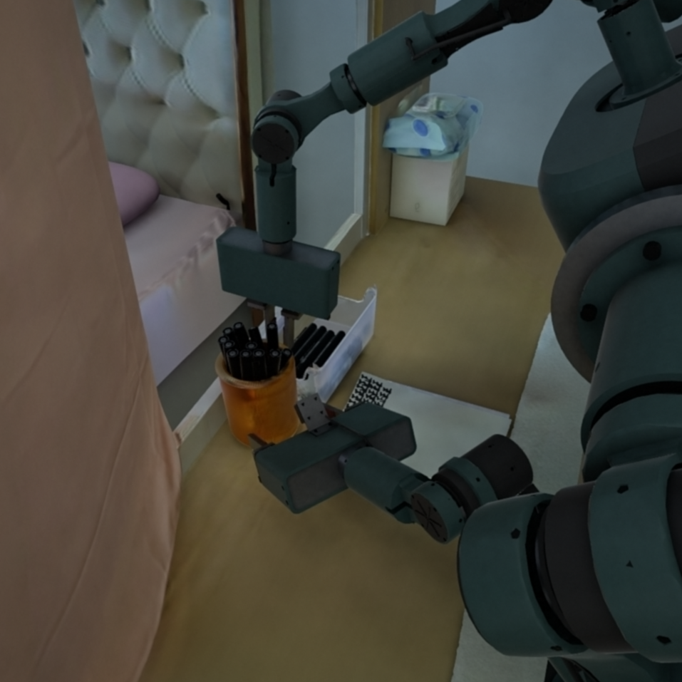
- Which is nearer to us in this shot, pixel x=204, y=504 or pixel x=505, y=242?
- Pixel x=204, y=504
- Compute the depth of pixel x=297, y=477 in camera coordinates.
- 66.3 centimetres
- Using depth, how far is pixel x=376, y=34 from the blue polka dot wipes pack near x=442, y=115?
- 21.2 centimetres
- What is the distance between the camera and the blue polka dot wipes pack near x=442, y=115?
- 123.8 centimetres
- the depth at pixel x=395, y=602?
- 70.9 centimetres
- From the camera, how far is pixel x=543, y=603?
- 35.6 centimetres
